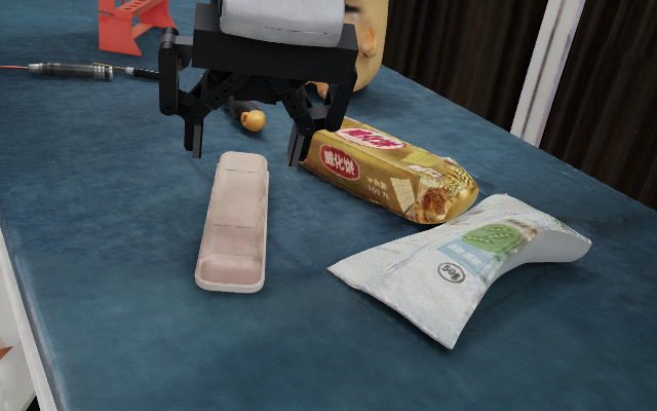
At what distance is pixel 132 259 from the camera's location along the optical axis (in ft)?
1.535

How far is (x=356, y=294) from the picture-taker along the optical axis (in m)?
0.468

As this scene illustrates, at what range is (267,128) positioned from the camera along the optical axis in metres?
0.725

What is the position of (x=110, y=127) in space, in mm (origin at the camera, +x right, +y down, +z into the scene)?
(-227, -81, 668)

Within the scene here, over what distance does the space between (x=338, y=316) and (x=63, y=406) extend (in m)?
0.181

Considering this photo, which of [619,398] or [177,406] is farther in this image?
[619,398]

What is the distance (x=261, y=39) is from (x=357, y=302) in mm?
208

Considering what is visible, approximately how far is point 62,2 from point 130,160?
0.640 metres

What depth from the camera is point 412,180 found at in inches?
21.96

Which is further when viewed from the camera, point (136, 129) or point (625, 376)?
point (136, 129)

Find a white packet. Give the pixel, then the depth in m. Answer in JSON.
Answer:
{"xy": [437, 294], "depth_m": 0.445}

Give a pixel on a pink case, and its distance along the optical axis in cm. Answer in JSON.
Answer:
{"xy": [235, 226], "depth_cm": 48.0}

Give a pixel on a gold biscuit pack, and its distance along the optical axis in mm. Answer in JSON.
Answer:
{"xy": [427, 176], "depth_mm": 549}

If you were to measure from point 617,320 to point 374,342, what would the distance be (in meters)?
0.199

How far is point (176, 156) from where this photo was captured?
629mm

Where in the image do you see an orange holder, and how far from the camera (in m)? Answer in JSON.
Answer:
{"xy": [121, 41], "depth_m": 0.889}

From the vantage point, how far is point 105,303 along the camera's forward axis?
0.420 meters

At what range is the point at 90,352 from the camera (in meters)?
0.379

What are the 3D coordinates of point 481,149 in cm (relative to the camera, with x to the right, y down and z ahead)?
(18.2, -6.7, 76.1)

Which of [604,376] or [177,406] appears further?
[604,376]

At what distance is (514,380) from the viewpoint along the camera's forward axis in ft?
1.343
